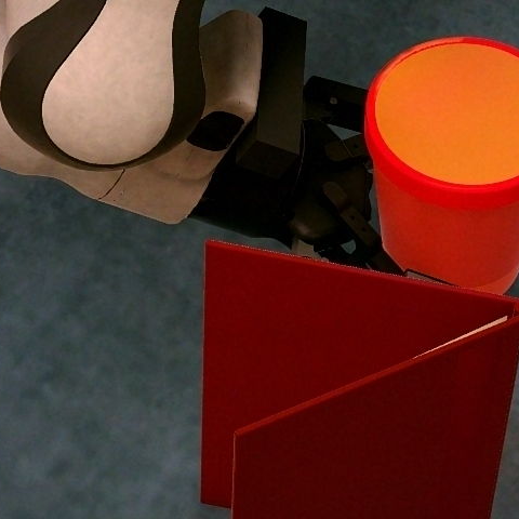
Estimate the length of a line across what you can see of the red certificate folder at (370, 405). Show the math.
True span ≈ 16.0 cm
Edge pixels: (202, 375), (505, 430)
Span in pixels = √((505 - 202)² + (430 - 375)²) = 308 px
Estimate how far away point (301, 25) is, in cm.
159.2
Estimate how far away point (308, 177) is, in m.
1.63
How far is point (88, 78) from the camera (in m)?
1.42
